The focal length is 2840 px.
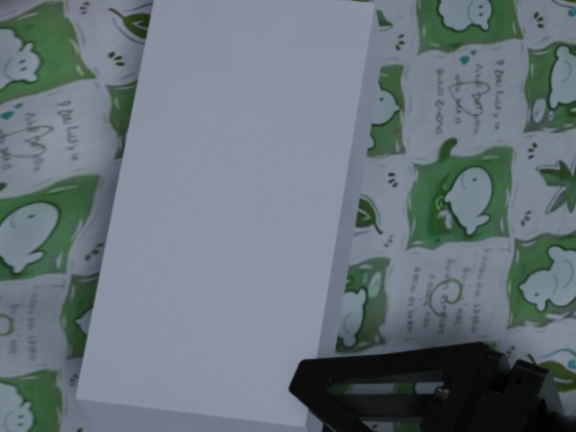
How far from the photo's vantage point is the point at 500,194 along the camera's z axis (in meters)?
1.297

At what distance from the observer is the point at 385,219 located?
1303mm

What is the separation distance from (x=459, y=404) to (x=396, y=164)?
9.09 inches

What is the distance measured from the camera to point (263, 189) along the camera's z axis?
1.173m

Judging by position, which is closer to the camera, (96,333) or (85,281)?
(96,333)

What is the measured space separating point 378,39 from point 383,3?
128 mm

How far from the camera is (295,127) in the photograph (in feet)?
3.874

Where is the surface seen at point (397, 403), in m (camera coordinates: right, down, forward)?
(0.045, 0.078, 1.178)

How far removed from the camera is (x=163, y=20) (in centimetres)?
120.9

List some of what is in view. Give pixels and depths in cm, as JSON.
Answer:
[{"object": "white box lid", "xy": [245, 158], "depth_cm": 117.9}]

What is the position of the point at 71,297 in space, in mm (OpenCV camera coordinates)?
(-100, 38, 1316)

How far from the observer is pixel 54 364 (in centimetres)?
130.5

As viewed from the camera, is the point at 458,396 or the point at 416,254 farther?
the point at 416,254

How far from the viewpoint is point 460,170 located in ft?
4.282

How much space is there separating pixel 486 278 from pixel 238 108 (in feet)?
0.534

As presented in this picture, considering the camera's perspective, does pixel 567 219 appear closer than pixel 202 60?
No

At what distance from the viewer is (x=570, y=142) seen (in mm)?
1301

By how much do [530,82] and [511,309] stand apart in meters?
0.112
